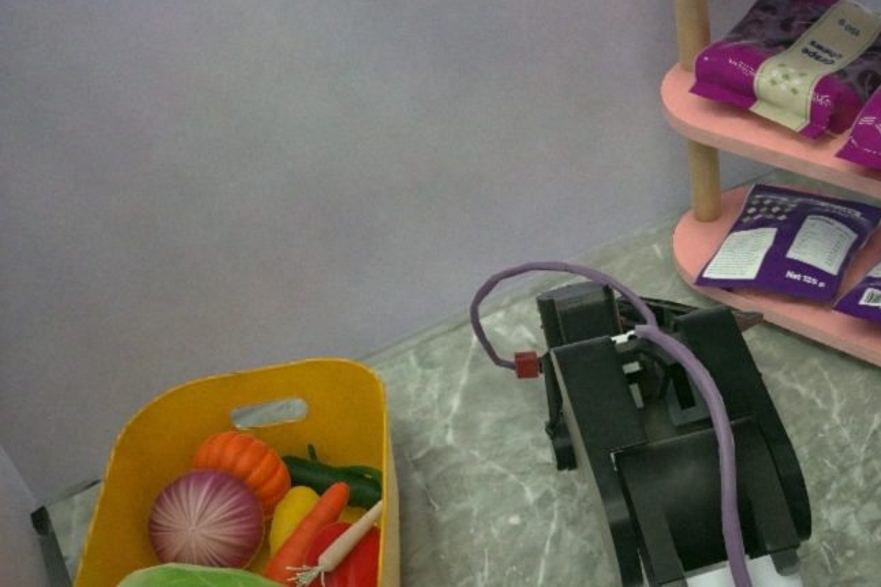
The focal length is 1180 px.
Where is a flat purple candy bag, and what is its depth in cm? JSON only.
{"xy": [812, 246], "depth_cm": 106.9}
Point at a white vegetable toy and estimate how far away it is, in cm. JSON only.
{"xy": [348, 538], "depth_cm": 84.8}
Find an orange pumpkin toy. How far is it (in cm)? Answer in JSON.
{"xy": [217, 456], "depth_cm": 93.6}
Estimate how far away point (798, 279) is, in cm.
104.6
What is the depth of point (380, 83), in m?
1.03
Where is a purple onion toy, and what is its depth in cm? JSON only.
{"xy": [219, 524], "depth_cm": 90.5}
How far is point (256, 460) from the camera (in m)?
0.94
